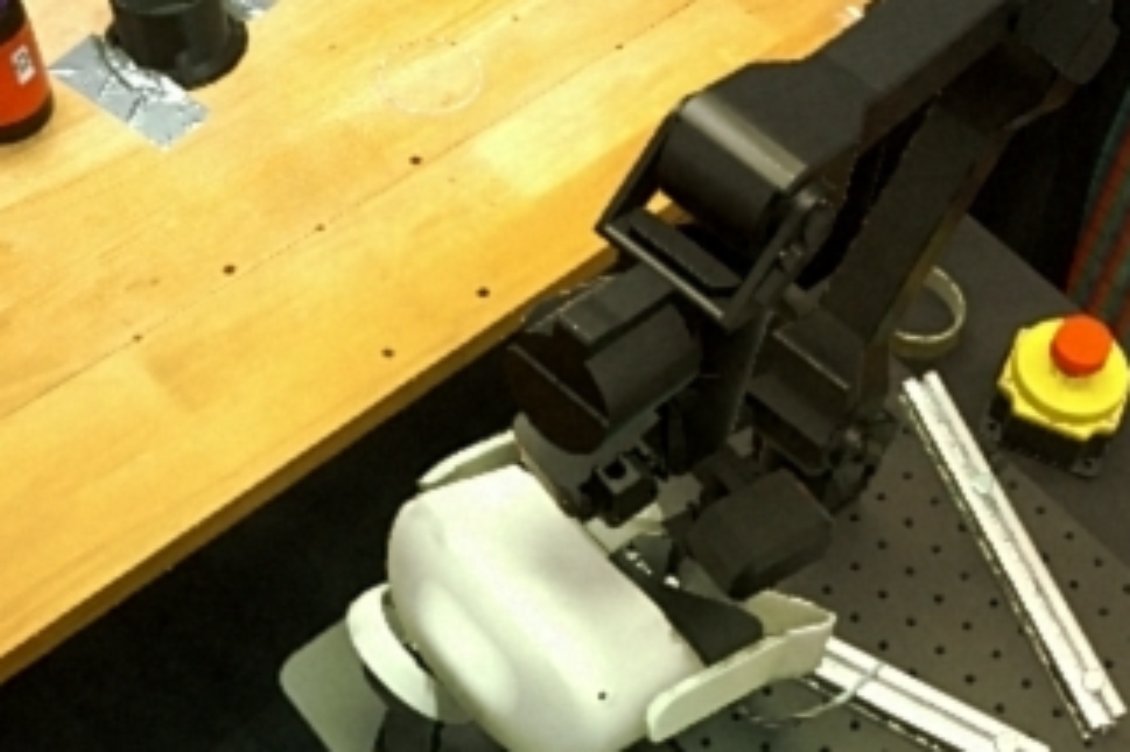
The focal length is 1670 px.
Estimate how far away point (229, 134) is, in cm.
123.3
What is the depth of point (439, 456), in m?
2.074
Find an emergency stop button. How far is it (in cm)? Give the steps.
Pixel: (1082, 372)
Edges: (1000, 365), (1118, 412)
Size in pixels = √((1118 - 1000)² + (412 - 365)²) = 127 px
Actual size ≈ 8.5 cm
Distance = focal length × actual size / size in pixels = 1670 × 8.5 / 127 = 111.8 cm
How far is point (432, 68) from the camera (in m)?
1.295
